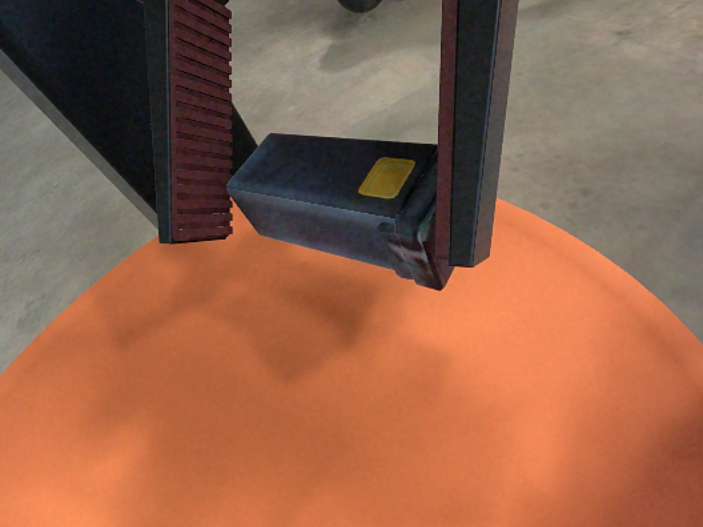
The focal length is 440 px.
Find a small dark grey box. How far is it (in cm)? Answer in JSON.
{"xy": [377, 221], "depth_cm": 10.4}
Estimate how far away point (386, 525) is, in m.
0.110
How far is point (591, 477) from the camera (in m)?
0.105
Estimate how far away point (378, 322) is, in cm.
14.9
